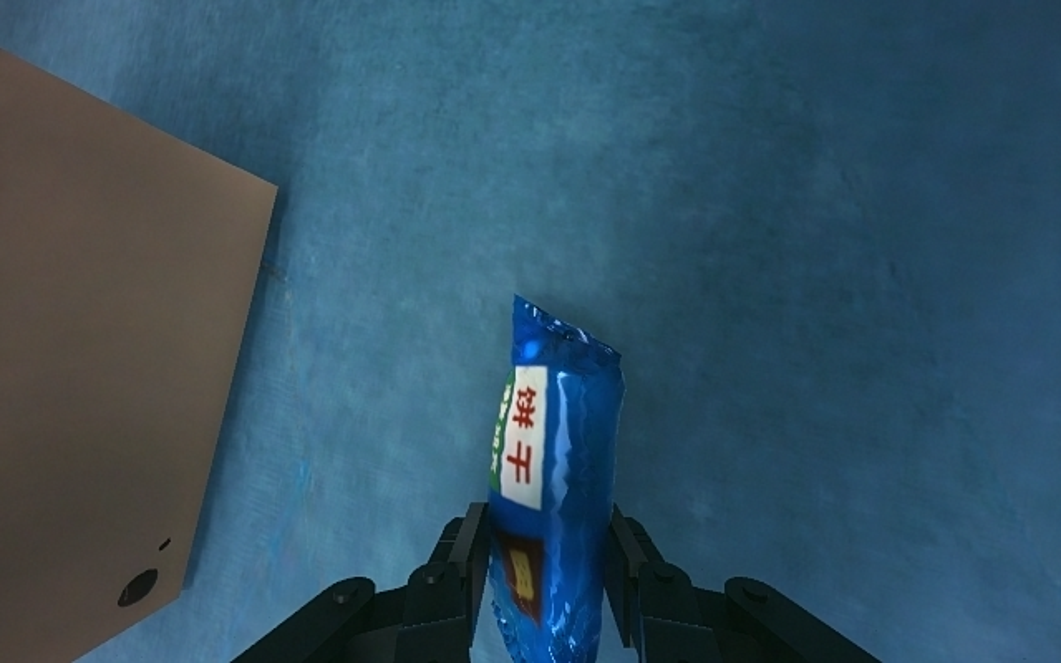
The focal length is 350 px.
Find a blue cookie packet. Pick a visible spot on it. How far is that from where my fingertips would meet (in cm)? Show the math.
Where the fingertips would meet: pixel (543, 537), depth: about 12.3 cm
Blue cookie packet: pixel (566, 411), depth: about 10.3 cm
Ahead = object depth - fingertip depth = 10.3 - 12.3 = -2.0 cm
Right of the fingertips: about 0.6 cm
Down from the fingertips: about -4.8 cm
Distance = sqrt(ahead^2 + right^2 + down^2) = sqrt((-2.0)^2 + 0.6^2 + (-4.8)^2) = 5.2 cm
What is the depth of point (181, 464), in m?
0.171
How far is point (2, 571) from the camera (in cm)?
12.2
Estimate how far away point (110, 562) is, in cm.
15.2
